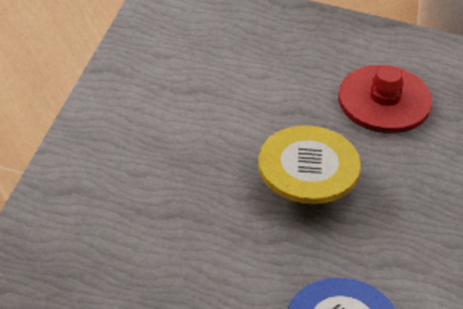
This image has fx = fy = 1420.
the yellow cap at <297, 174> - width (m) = 0.060
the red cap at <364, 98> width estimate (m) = 0.060
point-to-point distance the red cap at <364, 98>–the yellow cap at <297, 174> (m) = 0.102
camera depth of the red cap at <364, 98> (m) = 0.907
